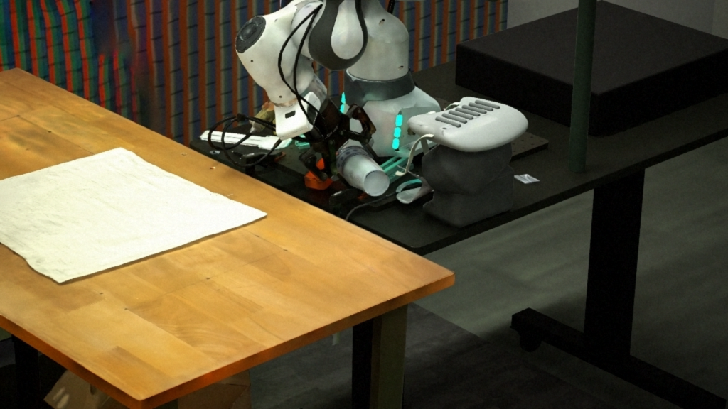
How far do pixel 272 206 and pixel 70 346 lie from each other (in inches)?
21.95

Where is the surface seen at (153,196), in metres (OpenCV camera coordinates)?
(-0.347, -0.013, 3.159)

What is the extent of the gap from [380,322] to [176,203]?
1.396 feet

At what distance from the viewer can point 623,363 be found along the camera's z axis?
419.9 cm

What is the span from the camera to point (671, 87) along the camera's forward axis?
3.77 metres

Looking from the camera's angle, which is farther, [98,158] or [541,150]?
[541,150]

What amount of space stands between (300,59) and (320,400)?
125.7cm

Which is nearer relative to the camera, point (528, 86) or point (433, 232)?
point (433, 232)

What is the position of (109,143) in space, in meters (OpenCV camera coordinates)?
(-0.447, -0.107, 3.370)

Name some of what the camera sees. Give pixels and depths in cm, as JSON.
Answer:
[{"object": "headset", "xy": [473, 189], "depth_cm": 322.7}, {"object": "white cloth", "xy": [56, 216], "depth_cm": 307.7}]

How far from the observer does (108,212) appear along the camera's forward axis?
10.153 ft

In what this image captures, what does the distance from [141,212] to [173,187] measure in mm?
114

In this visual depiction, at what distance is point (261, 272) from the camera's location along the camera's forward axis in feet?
9.55

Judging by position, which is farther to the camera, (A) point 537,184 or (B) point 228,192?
(A) point 537,184

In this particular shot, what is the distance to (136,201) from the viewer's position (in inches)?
123.61

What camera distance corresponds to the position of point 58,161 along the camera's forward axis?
10.803 ft

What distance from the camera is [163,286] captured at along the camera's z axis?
286.1 cm

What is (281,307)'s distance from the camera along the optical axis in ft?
9.20
